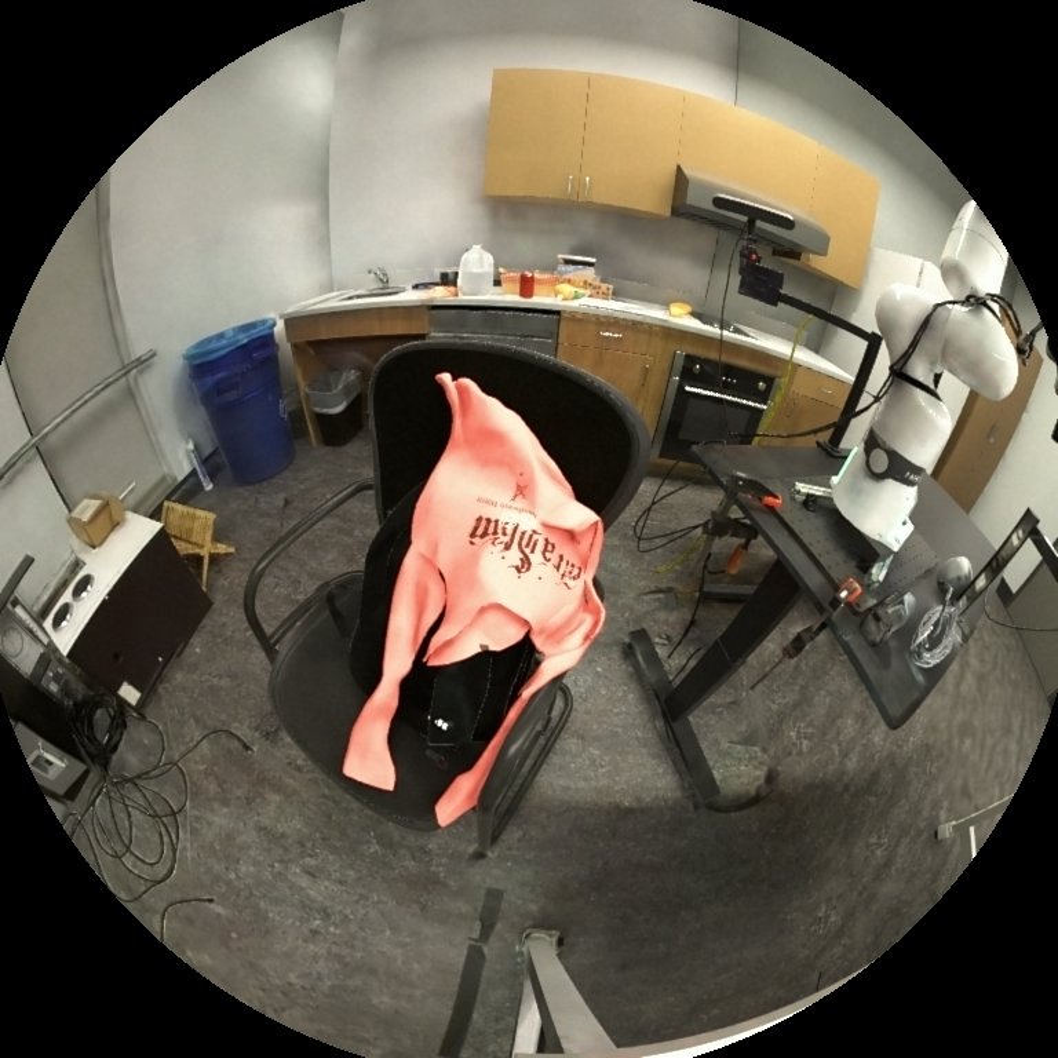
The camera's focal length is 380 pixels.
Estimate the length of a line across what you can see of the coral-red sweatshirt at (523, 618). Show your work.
Physical size ≈ 30.4 cm
Edge pixels: (395, 588), (596, 635)
Size in the image = √((596 - 395)² + (635 - 588)²) = 206 px
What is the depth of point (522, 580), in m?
0.457
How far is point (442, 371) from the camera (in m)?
0.609
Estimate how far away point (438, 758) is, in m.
0.452
